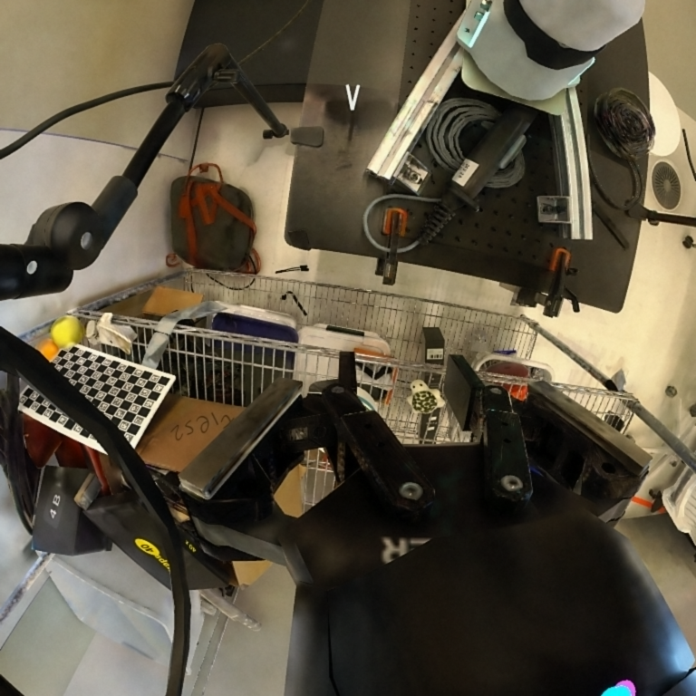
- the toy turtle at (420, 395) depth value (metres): 0.575
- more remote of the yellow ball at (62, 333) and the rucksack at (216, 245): rucksack
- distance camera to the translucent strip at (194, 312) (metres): 0.695
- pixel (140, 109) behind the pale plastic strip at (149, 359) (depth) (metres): 0.121
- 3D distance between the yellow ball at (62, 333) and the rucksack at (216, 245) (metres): 0.695
